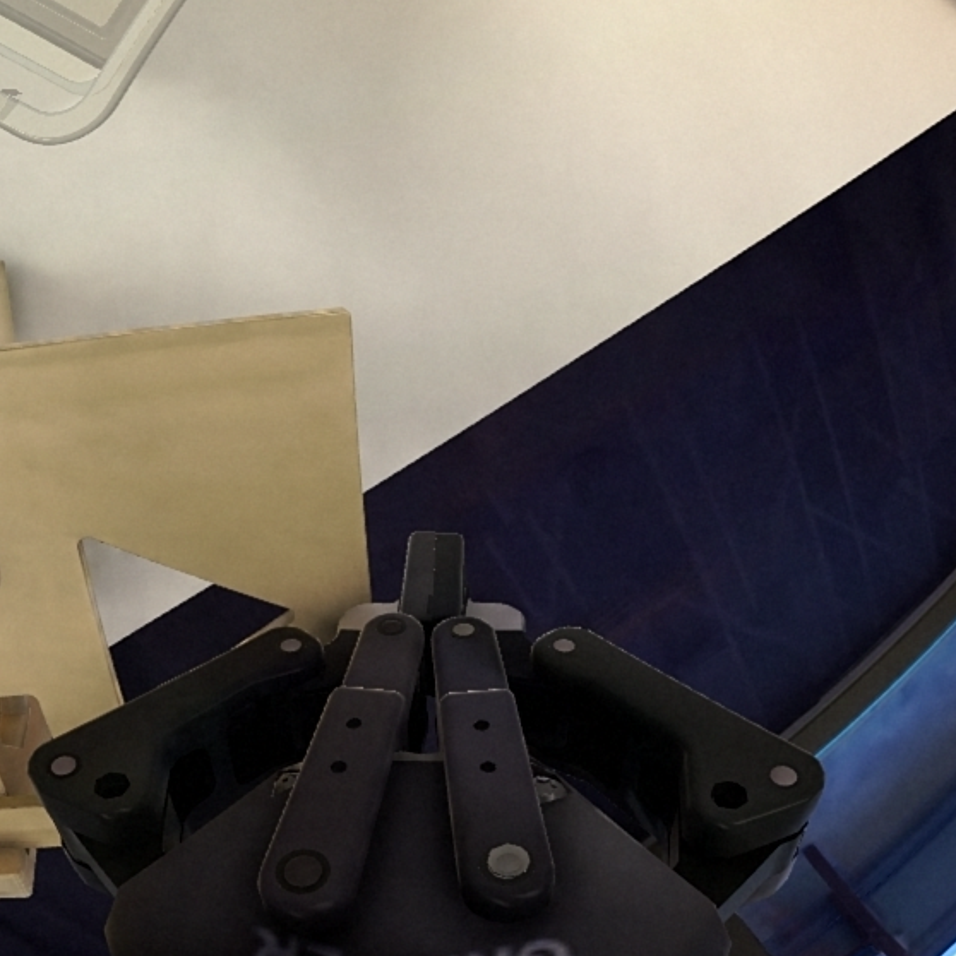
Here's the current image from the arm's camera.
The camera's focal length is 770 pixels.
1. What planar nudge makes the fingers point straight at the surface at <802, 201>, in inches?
right: 6.4 / up: 3.2
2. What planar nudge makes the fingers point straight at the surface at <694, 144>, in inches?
right: 4.0 / up: 4.1
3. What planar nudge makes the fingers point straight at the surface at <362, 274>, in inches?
left: 1.3 / up: 2.1
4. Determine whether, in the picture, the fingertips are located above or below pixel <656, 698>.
above
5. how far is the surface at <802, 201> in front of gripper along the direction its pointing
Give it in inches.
7.1
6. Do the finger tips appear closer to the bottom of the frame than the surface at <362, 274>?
yes
